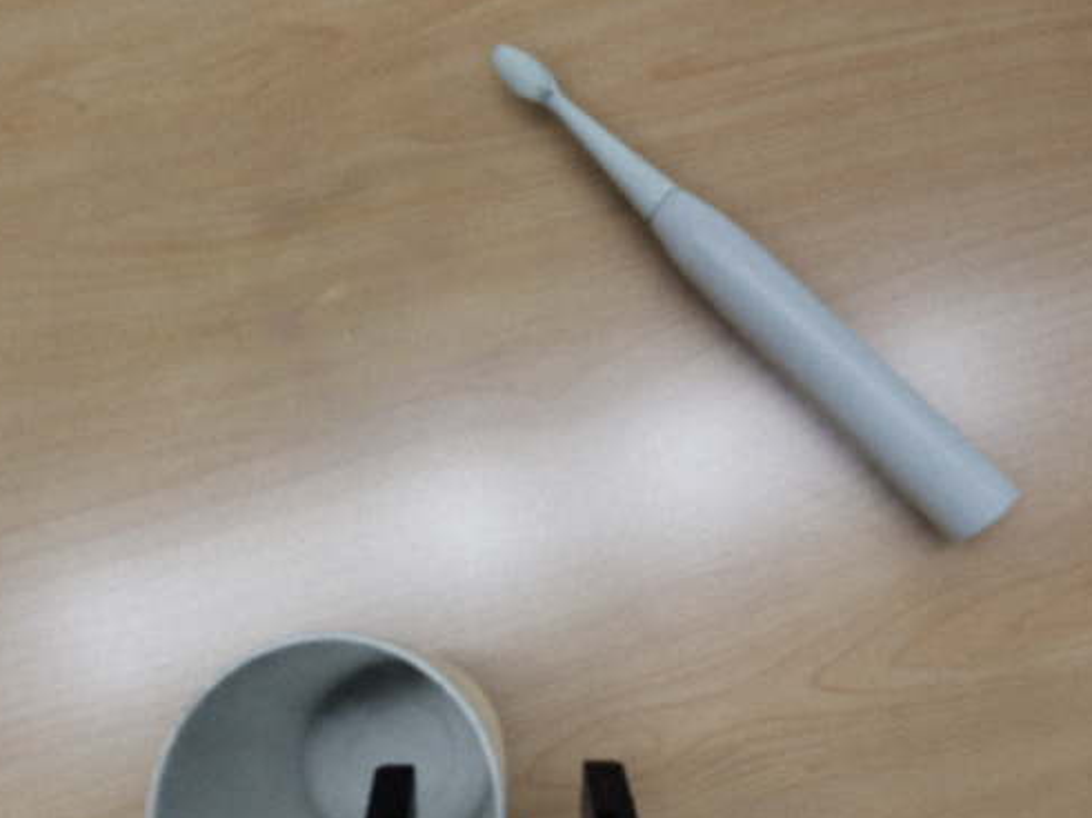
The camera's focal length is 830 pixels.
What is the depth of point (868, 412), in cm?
25.5
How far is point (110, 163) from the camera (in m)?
0.304
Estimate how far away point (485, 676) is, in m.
0.268
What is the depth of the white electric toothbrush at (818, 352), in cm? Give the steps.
True size ≈ 21.9 cm
Endpoints: (502, 44), (993, 522)
Size in the image = √((993 - 502)² + (522 - 44)²) = 685 px
Distance = focal length · true size / size in the image = 830 · 21.9 / 685 = 26.5 cm
